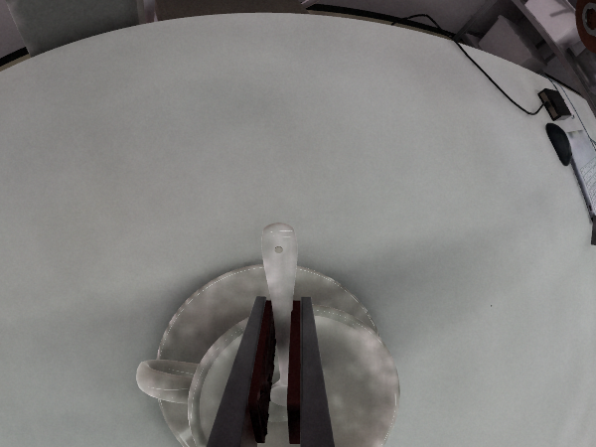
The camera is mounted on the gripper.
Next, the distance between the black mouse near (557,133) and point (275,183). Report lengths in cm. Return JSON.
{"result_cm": 59.3}
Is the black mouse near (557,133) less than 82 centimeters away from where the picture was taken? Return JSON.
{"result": true}
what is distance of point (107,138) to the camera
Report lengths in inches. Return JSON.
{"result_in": 7.3}
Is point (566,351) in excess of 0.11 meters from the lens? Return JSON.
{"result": true}
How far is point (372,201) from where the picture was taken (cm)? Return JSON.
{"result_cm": 23.4}
